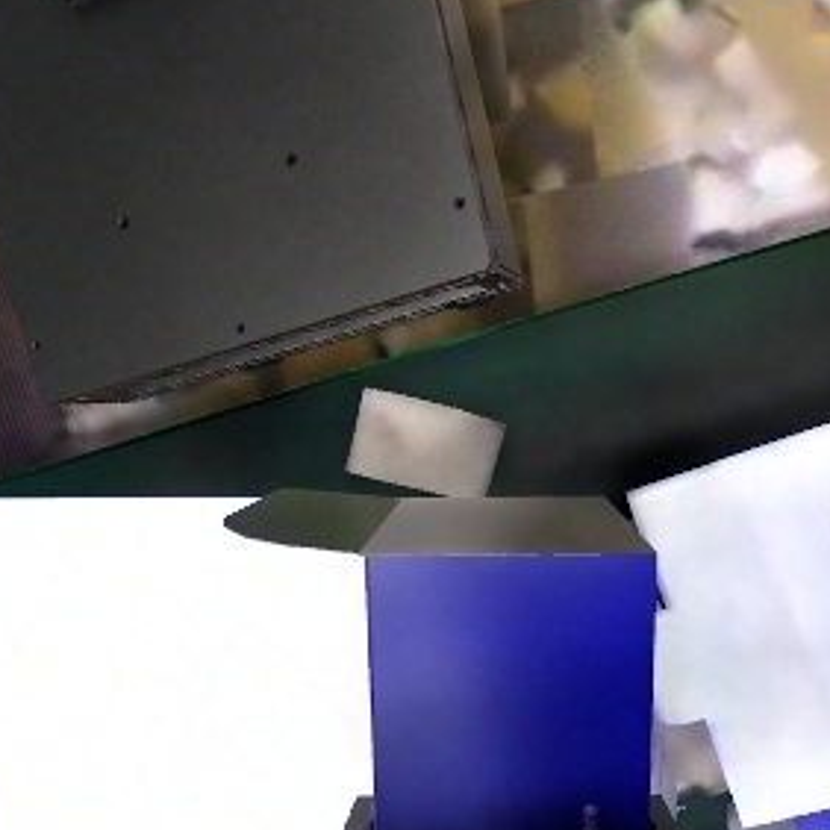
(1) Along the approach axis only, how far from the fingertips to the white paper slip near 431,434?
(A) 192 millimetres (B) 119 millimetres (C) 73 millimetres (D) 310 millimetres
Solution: (A)
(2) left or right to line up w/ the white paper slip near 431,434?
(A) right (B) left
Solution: (B)
